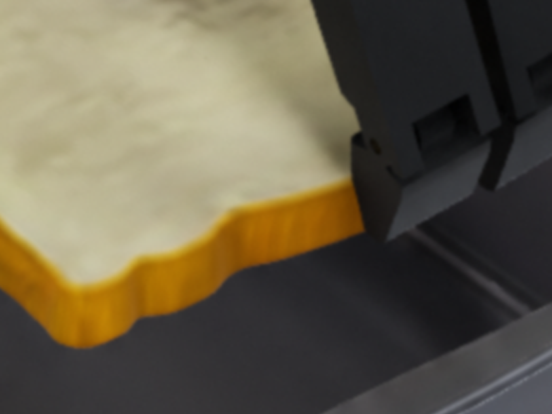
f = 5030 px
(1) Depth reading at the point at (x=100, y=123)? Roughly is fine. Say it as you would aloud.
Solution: one hundred seven centimetres
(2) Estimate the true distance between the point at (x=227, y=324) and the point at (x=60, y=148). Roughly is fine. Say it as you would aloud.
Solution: sixteen centimetres
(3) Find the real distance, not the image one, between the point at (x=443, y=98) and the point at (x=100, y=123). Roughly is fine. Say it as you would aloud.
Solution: eight centimetres
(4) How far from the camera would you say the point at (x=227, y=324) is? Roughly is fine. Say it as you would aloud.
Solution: one hundred twenty-two centimetres
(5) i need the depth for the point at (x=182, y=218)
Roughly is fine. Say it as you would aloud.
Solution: one hundred five centimetres
